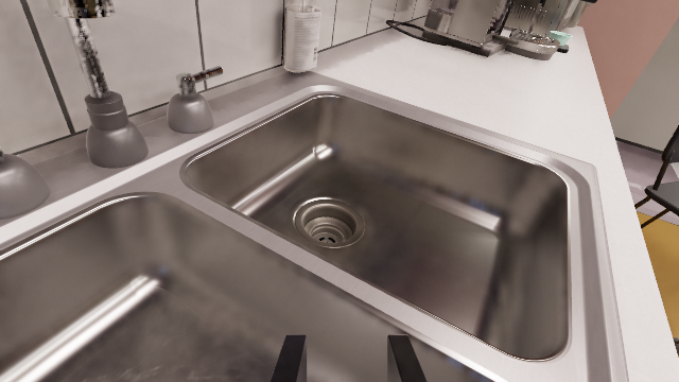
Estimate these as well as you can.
sensor-to-espresso machine at pixel 474,27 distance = 98 centimetres
the faucet handle at pixel 190,81 compared to the drip tray at pixel 535,46, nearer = the faucet handle
measured depth of the spot at 203,337 = 36 centimetres
direct distance the espresso machine at pixel 474,27–the drip tray at pixel 535,46 = 22 centimetres
depth to the spot at 483,66 = 91 centimetres
